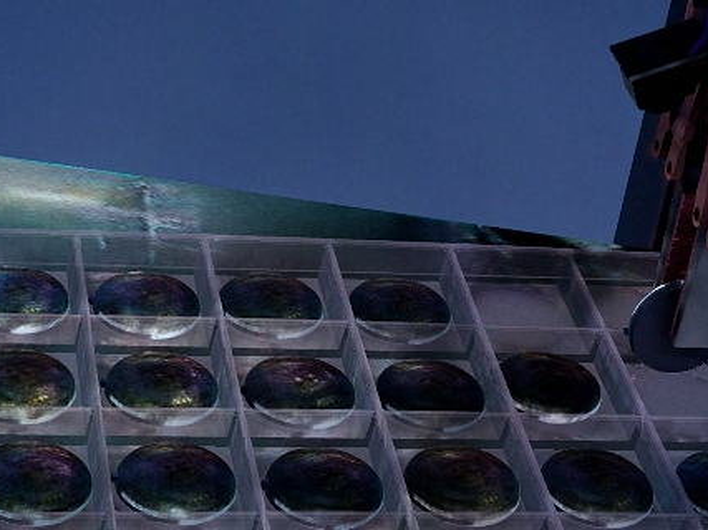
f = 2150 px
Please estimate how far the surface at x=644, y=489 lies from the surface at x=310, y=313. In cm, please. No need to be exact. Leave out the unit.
16

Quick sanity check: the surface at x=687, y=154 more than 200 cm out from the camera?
No

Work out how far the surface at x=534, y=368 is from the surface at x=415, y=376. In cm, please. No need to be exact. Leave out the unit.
5

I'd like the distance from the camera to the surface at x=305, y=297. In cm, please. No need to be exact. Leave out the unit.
92

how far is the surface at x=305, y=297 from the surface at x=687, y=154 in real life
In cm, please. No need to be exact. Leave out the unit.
17

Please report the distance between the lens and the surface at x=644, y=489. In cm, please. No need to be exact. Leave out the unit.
83

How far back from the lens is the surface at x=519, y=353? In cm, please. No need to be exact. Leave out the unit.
90

